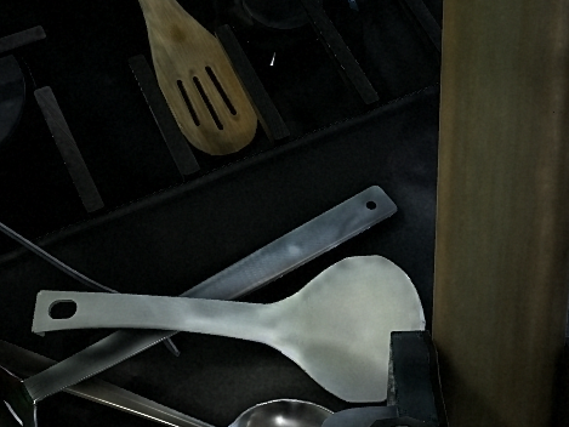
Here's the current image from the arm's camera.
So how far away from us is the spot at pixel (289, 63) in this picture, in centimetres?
About 59.1 cm.
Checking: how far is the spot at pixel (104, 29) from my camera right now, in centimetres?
Roughly 59.8 cm from the viewpoint.
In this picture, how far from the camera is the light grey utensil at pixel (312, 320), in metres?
The camera is 0.458 m from the light grey utensil at pixel (312, 320).
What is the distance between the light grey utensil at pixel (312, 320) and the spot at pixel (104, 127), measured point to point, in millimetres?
Best guess: 212 mm.
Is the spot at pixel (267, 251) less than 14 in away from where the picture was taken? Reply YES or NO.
NO.
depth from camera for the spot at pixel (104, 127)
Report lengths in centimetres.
It's 57.9 cm away.
